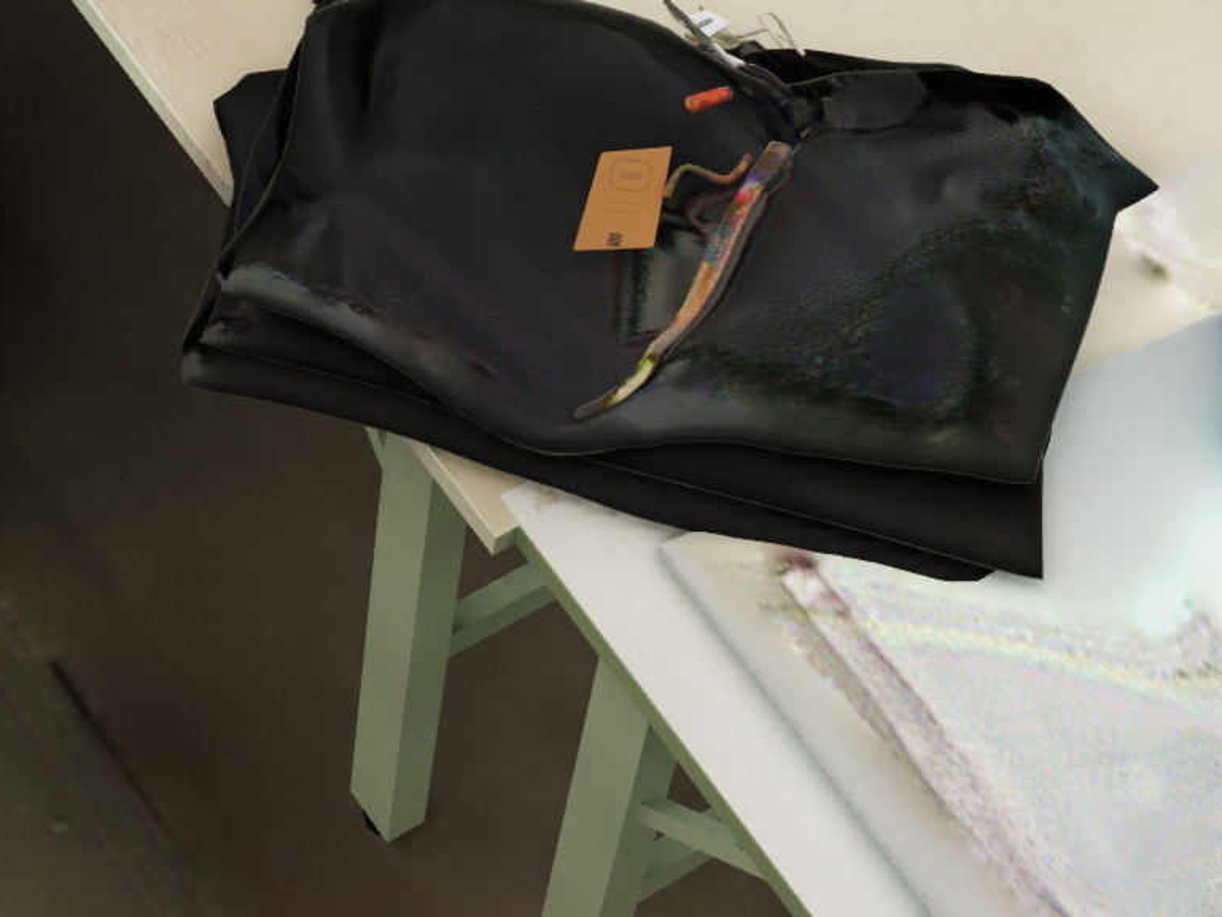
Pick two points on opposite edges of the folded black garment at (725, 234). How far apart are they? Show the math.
Actual span ≈ 60.8 cm
Endpoints: (257, 205), (1107, 258)
Apparent span = √((1107 - 257)² + (258 - 205)²) = 852 px
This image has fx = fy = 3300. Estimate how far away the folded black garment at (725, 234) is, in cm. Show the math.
Depth = focal length · actual span / apparent span = 3300 · 60.8 / 852 = 235.5 cm
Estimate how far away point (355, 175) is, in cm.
234.4
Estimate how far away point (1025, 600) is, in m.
2.297
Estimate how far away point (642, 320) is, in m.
2.330
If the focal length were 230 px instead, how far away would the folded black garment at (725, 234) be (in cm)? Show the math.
Depth = focal length · actual span / apparent span = 230 · 60.8 / 852 = 16.4 cm
